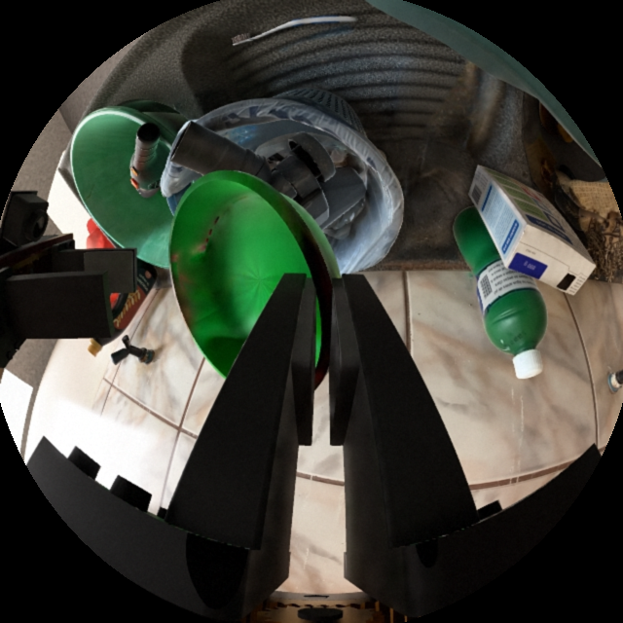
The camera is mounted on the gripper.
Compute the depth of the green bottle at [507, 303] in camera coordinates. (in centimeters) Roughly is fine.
Its depth is about 16 centimeters.
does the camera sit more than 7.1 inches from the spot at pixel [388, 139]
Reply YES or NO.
YES
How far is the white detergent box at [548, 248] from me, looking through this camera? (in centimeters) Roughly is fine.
It's about 12 centimeters away.
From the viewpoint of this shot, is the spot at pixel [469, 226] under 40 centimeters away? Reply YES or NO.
YES
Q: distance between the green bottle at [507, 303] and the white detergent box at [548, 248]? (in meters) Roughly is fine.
Around 0.08 meters.
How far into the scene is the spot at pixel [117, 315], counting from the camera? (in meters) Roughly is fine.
About 0.44 meters.
